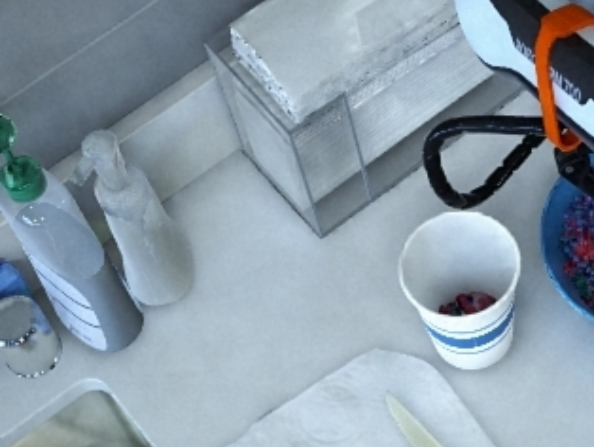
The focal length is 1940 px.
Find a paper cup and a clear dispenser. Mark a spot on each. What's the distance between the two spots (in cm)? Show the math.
Paper cup: at (436, 254), depth ≈ 144.1 cm
Clear dispenser: at (313, 175), depth ≈ 146.9 cm
Gap across the image ≈ 11.2 cm
Depth gap = 146.9 - 144.1 = 2.8 cm
Distance = sqrt(gap across the image^2 + depth gap^2) = sqrt(11.2^2 + 2.8^2) = 11.5 cm
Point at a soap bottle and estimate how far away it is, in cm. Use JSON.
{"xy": [110, 300], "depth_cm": 143.4}
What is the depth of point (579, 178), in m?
1.35
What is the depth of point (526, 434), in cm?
144.8
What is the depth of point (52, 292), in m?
1.46
